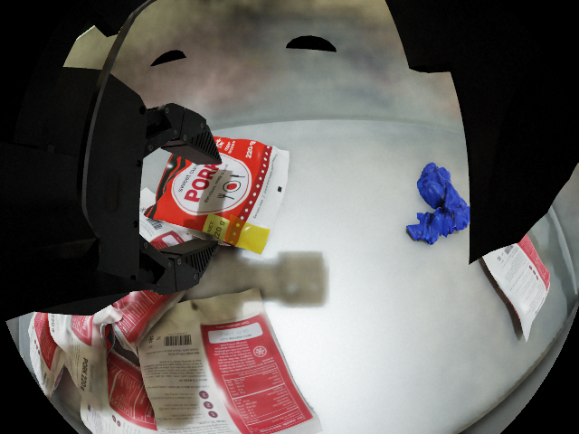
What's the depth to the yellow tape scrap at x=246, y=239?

20.5 centimetres

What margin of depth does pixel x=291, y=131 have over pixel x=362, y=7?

14.4 centimetres

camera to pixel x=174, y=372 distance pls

12.1 centimetres

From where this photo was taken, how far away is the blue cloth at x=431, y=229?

20.4 centimetres

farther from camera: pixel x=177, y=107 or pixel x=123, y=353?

pixel x=123, y=353

